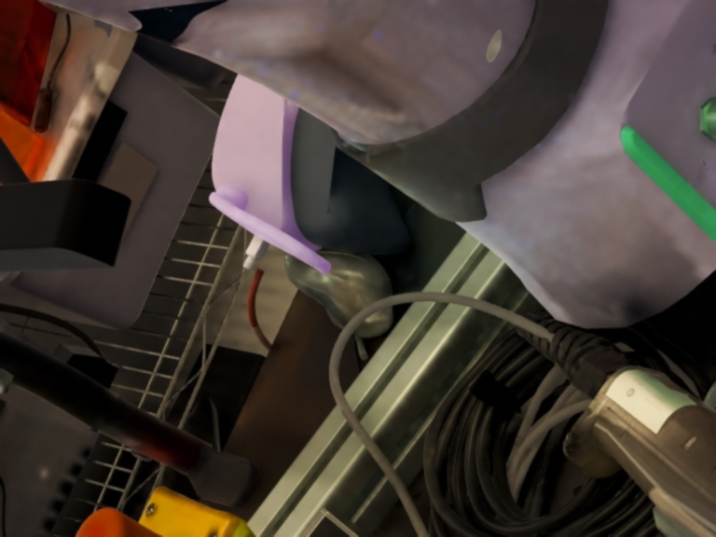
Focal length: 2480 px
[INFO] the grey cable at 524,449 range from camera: 4ft
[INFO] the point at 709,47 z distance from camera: 3ft
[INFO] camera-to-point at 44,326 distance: 10ft
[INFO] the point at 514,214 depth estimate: 3ft
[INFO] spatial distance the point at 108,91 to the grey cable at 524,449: 4ft
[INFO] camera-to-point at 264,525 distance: 4ft
